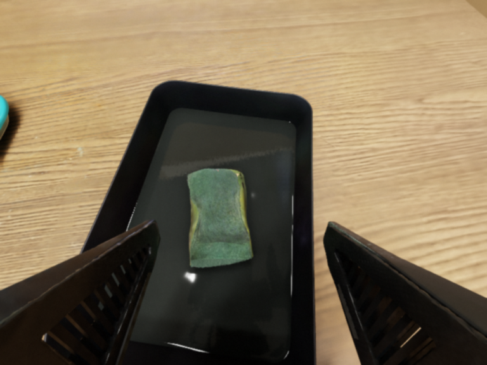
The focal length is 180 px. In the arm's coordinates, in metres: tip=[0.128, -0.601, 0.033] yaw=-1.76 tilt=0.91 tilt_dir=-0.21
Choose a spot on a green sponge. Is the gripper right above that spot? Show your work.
Green sponge: pixel (210, 188)
Where the gripper would land: (239, 238)
Error right in the picture ≈ -0.029 m
Error up in the picture ≈ 0.046 m
Picture right, in the arm's axes = (cos(yaw), sin(yaw)) = (cos(-1.76), sin(-1.76)) = (-0.188, -0.982)
Picture up, in the arm's axes = (-sin(yaw), cos(yaw)) = (0.982, -0.188)
Move = error right * picture right + error up * picture up = -0.029 * (-0.188, -0.982) + 0.046 * (0.982, -0.188) = (0.051, 0.020) m
Goal = tip + move = (0.128, -0.601) + (0.051, 0.020) = (0.179, -0.581) m
Length of the move = sqrt(0.051^2 + 0.020^2) = 0.055 m
Lined up (within 0.02 m)? 0.055 >= 0.02, so no
